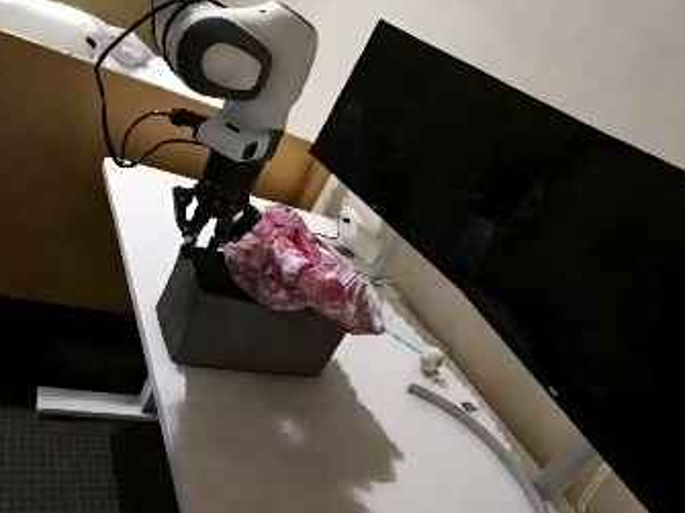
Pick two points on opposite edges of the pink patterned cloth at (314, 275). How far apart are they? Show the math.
Physical span ≈ 12.5 cm
Endpoints: (279, 310), (336, 255)
Span in the image = √((336 - 279)² + (310 - 255)²) = 79 px
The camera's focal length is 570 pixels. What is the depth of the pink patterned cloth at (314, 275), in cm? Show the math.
Depth = focal length · physical span / span in the image = 570 · 12.5 / 79 = 90.2 cm
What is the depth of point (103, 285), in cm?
176.5
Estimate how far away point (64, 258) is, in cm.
166.9
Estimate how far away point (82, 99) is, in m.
1.43
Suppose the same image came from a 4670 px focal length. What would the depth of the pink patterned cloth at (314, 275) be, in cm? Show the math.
Depth = focal length · physical span / span in the image = 4670 · 12.5 / 79 = 738.9 cm
